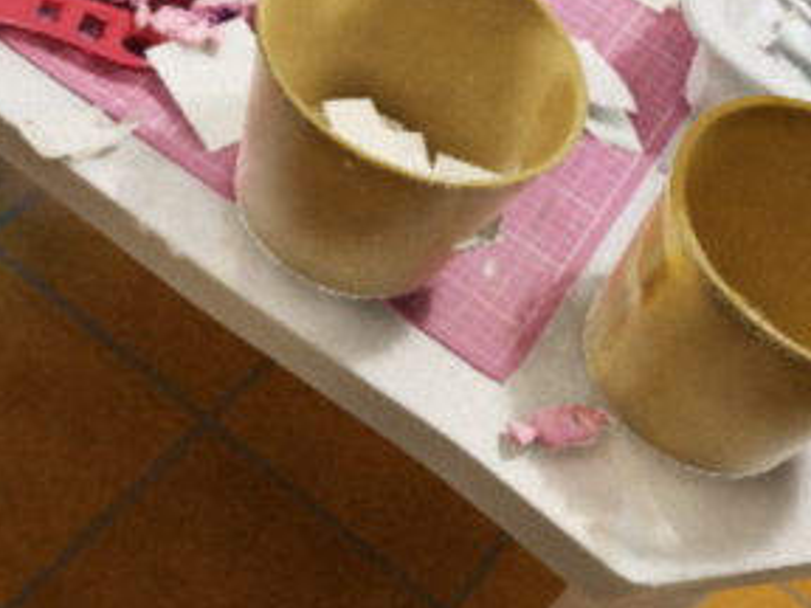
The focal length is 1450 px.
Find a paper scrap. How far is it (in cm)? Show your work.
Location: (49, 136)
Endpoints: (20, 132), (126, 132)
Apparent size = 126 - 20 = 106 px
Actual size ~ 5.4 cm
Depth = focal length * actual size / apparent size = 1450 * 5.4 / 106 = 73.9 cm
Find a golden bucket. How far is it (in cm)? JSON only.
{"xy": [398, 38], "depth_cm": 74.1}
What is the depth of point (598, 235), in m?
0.788
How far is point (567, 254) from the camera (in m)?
0.775
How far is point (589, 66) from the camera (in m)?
0.830
